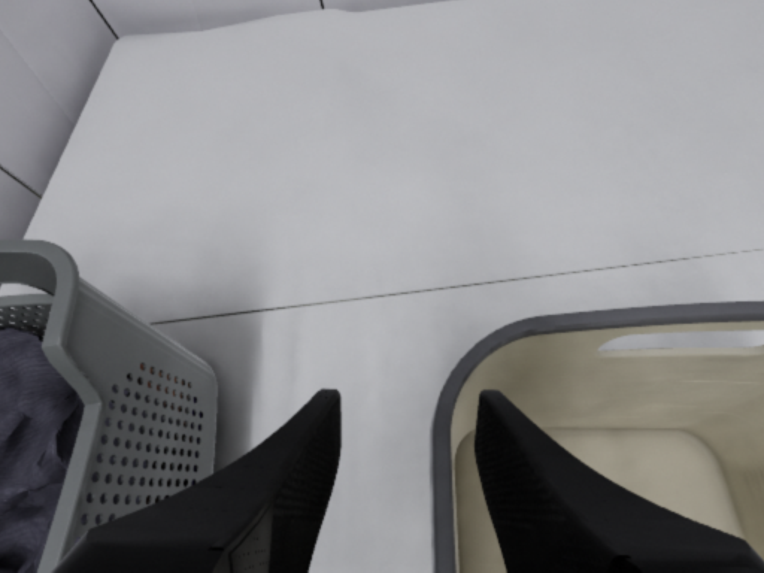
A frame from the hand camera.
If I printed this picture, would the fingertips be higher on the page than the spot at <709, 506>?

Yes.

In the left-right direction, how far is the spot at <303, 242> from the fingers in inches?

Close to 5.0 inches left.

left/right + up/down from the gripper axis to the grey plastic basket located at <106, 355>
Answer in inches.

Go 7.3 inches left and 1.4 inches down.

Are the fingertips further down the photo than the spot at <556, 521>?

No.

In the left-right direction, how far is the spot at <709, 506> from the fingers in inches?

Close to 9.2 inches right.

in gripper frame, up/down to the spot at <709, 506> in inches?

Roughly 7.1 inches down.

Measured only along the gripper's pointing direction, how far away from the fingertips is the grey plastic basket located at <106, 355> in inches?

The grey plastic basket located at <106, 355>: 4.5 inches.

